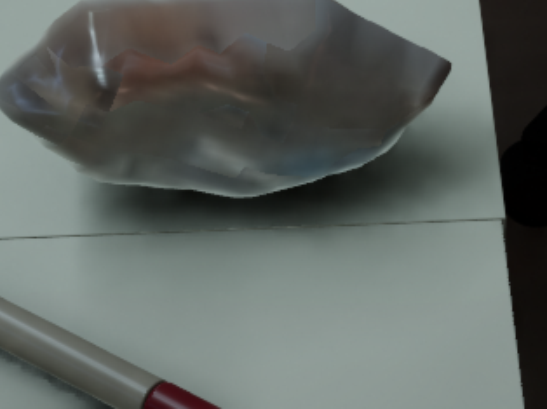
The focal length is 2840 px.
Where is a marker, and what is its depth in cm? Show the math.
Location: (65, 357)
Opposite edges: (70, 384), (91, 343)
Apparent size = √((91 - 70)² + (384 - 343)²) = 46 px
Real size ≈ 1.5 cm
Depth = focal length × real size / apparent size = 2840 × 1.5 / 46 = 92.6 cm
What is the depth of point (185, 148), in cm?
95.6
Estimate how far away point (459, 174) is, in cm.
100.4
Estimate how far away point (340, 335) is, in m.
0.938
